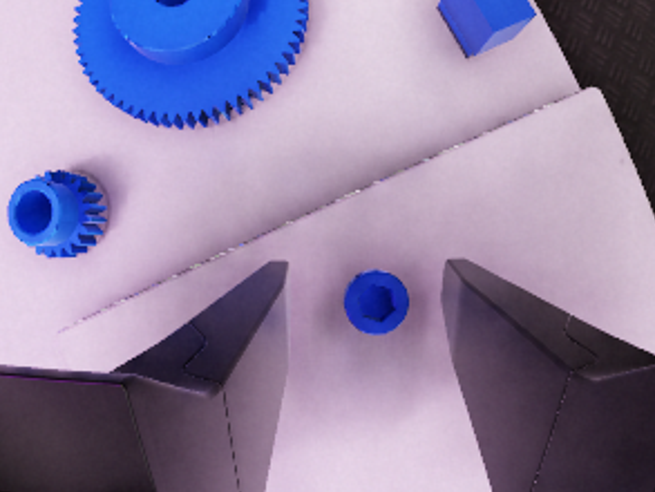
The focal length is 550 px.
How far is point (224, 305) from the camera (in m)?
0.084
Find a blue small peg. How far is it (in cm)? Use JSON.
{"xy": [369, 309], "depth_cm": 11.4}
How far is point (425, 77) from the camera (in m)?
0.138
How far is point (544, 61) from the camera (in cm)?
13.8
